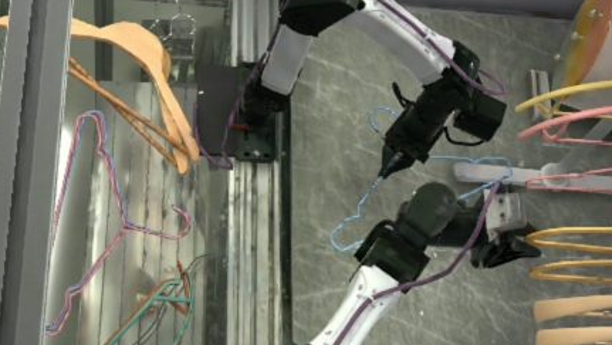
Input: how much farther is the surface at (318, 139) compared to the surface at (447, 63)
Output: Something like 0.34 m.
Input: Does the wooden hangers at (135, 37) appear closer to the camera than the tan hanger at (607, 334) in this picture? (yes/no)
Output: no
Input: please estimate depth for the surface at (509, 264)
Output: About 1.77 m.
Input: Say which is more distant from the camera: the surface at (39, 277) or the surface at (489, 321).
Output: The surface at (489, 321) is further away.
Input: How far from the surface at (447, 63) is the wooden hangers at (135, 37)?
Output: They're about 0.61 m apart.
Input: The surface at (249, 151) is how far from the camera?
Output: Roughly 1.75 m.
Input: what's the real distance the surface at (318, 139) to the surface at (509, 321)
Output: That's roughly 0.46 m.
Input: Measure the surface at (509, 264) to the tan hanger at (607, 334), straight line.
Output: About 0.51 m.
